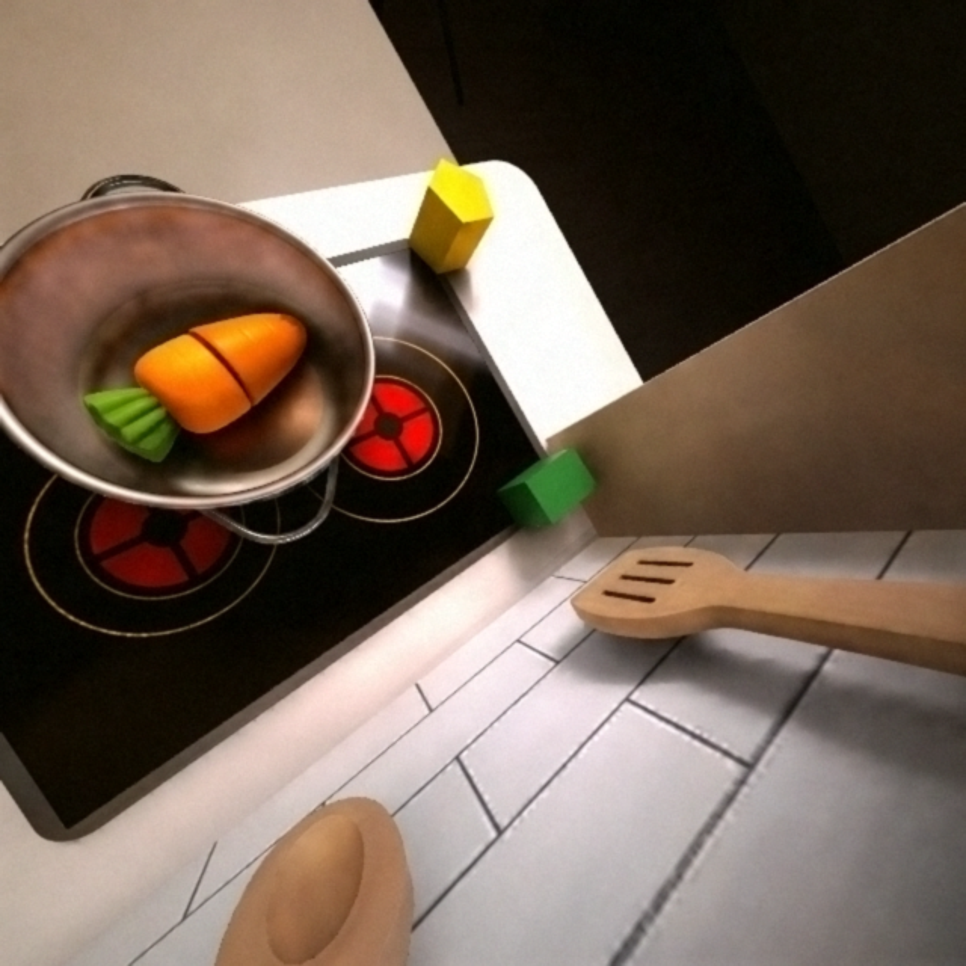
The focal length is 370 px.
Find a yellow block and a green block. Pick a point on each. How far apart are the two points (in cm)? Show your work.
Yellow block: at (455, 209), depth ≈ 20.2 cm
Green block: at (569, 485), depth ≈ 20.2 cm
Offset across the image ≈ 16.2 cm
Depth offset = 20.2 - 20.2 = 0.0 cm
Straight-line distance = sqrt(offset across the image^2 + depth offset^2) = sqrt(16.2^2 + 0.0^2) = 16.2 cm
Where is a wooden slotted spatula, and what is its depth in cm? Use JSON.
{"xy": [859, 621], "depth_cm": 6.9}
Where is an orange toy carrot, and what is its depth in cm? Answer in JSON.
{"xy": [270, 344], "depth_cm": 16.5}
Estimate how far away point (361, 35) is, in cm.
39.7
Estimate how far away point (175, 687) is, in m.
0.159
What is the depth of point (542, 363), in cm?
26.1
